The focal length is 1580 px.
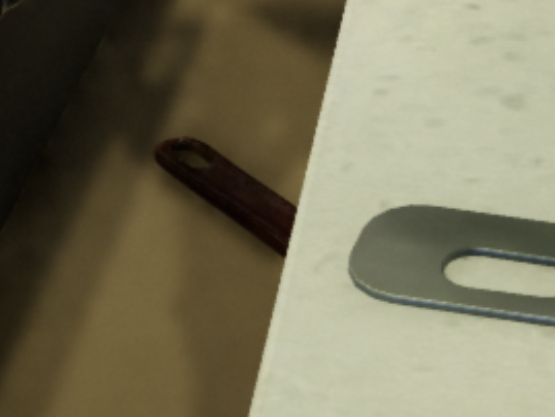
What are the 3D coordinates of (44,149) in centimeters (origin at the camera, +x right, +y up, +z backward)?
(-9.3, 2.3, -63.2)

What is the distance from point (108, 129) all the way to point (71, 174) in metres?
0.036

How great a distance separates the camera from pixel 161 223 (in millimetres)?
579

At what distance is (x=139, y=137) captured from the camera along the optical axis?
63.5 centimetres

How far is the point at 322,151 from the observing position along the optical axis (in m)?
0.242

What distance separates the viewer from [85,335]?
525 millimetres

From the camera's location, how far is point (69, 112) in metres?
0.657

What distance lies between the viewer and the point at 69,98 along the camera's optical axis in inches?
26.21

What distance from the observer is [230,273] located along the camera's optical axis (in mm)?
550

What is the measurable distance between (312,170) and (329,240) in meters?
0.020

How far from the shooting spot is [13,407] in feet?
1.625

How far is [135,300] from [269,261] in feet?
0.161

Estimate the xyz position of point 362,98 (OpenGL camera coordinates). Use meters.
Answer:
(0.014, 0.018, -0.256)

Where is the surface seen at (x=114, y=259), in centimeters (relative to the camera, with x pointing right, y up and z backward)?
(-5.7, -1.8, -56.2)

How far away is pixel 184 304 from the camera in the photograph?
53.6 cm
